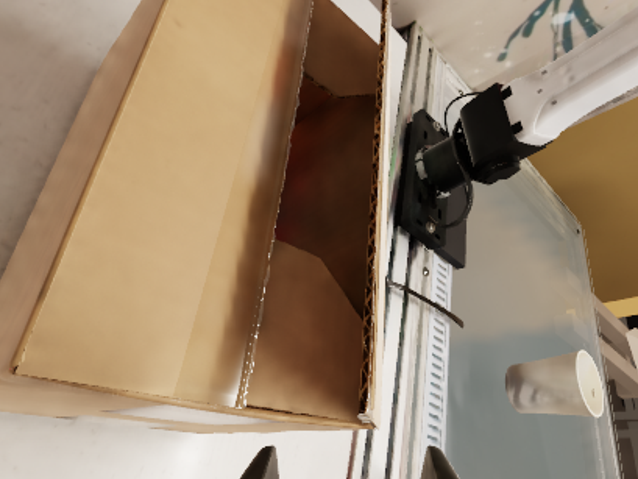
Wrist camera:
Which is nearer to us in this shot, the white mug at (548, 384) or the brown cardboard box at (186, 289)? the brown cardboard box
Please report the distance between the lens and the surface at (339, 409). 17.2 centimeters
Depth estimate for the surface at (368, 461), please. 37.8 centimeters
